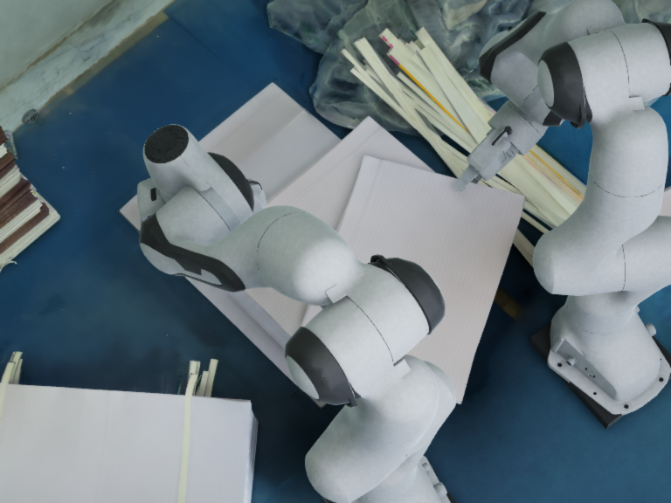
Between the cream strips at (394, 78) and the spot at pixel (445, 65), how far is it, in feet?

The distance of the spot at pixel (445, 65) from the cream strips at (394, 78) is about 0.3 feet.

Estimate the distance between the camera and the cream strips at (394, 78). (Unit: feet)

Looking through the camera, the cream strips at (394, 78) are about 8.7 feet away.

Estimate the distance between the camera and the spot at pixel (445, 65). (Unit: feet)

Relative to the camera, the spot at pixel (445, 65) sits at a depth of 8.7 feet.

